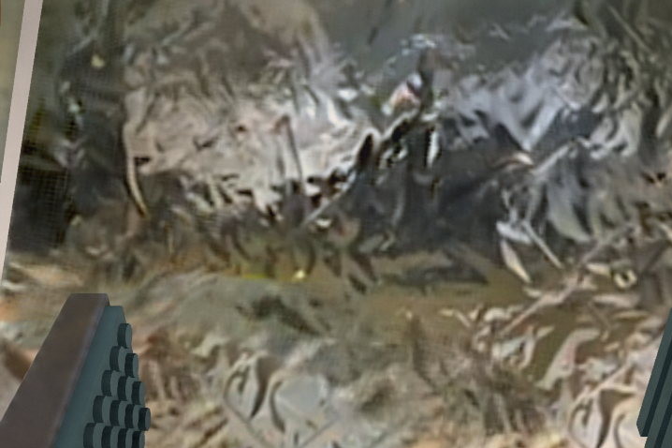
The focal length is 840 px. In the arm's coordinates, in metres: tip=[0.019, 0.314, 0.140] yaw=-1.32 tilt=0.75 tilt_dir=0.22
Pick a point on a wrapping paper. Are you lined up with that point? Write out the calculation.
Wrapping paper: pixel (9, 184)
Going straight down, the gripper lands at: (360, 339)
Error right in the image: about -0.133 m
Error up in the image: about 0.059 m
Image right, in the arm's axes = (cos(yaw), sin(yaw)) = (cos(-1.32), sin(-1.32)) = (0.248, -0.969)
Image up, in the arm's axes = (-sin(yaw), cos(yaw)) = (0.969, 0.248)
Move = error right * image right + error up * image up = -0.133 * (0.248, -0.969) + 0.059 * (0.969, 0.248) = (0.024, 0.144) m
Target = tip + move = (0.019, 0.314) + (0.024, 0.144) = (0.043, 0.458) m
Length of the move = sqrt(0.024^2 + 0.144^2) = 0.146 m
Lined up (within 0.02 m)? 0.146 >= 0.02, so no
